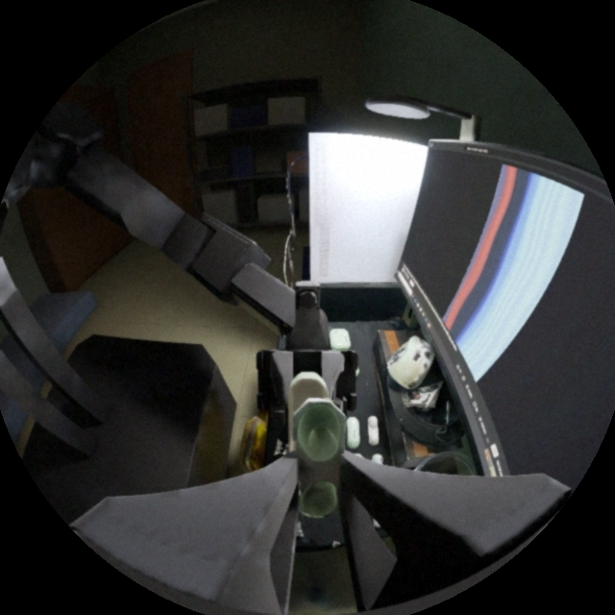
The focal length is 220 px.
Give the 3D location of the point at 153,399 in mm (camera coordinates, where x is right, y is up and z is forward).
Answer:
(-351, -209, 393)

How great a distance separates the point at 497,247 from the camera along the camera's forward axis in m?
0.18

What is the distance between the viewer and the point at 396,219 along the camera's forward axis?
0.44m

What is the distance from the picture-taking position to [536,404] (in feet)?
0.37

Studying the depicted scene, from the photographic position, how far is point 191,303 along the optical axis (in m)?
1.05

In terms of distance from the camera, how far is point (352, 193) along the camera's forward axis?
1.347ft

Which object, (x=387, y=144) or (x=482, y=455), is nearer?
(x=482, y=455)

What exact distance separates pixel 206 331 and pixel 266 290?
0.72 metres

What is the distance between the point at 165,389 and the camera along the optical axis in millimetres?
418

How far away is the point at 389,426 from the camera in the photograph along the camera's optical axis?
1.088ft

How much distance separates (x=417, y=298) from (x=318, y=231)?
0.815 ft

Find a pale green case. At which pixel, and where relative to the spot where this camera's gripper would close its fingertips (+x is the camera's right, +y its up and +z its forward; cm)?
(341, 340), offset (7.1, -1.0, 41.0)

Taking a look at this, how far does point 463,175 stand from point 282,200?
5.316 feet

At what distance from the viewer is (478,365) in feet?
0.68

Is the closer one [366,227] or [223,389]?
[366,227]

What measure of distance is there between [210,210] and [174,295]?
0.93m

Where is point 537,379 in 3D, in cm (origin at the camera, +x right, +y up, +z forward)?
(21.1, -6.6, 11.8)
